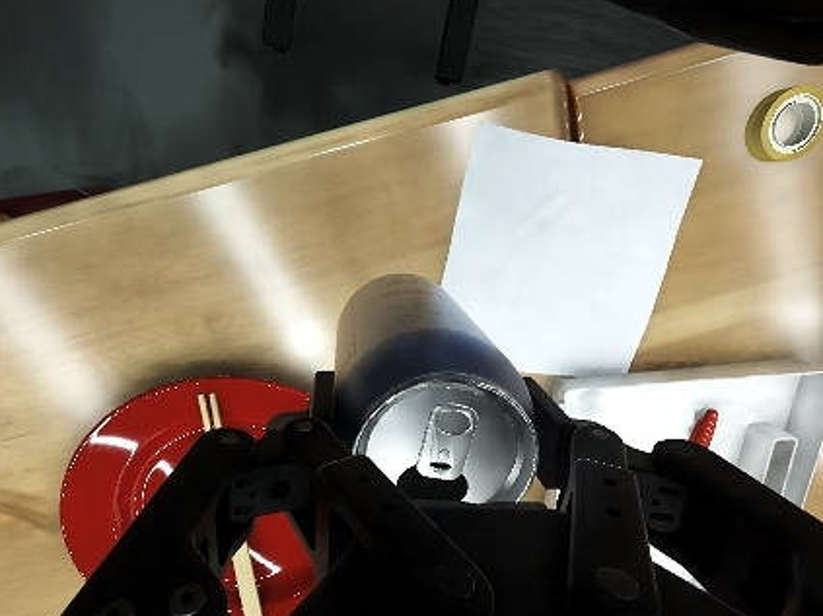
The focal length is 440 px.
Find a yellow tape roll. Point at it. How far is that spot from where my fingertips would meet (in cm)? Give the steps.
Where the fingertips would meet: at (420, 390), depth ≈ 16.8 cm
Yellow tape roll: at (806, 111), depth ≈ 28.7 cm
Ahead = object depth − fingertip depth = 28.7 − 16.8 = 11.9 cm
Right of the fingertips ≈ 26.9 cm
Down from the fingertips ≈ -16.5 cm
Distance = √(ahead² + right² + down²) = √(11.9² + 26.9² + (-16.5)²) = 33.7 cm
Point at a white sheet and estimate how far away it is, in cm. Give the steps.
Pixel: (534, 288)
Opposite edges: (540, 372), (588, 143)
Apparent size = √((588 − 540)² + (372 − 143)²) = 234 px
Real size ≈ 16.5 cm
Depth = focal length × real size ÷ apparent size = 440 × 16.5 ÷ 234 = 31.0 cm
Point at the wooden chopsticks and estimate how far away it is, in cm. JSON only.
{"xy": [253, 613], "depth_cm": 37.3}
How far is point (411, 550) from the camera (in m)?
0.072
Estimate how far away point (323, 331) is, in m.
0.323
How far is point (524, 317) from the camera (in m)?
0.325
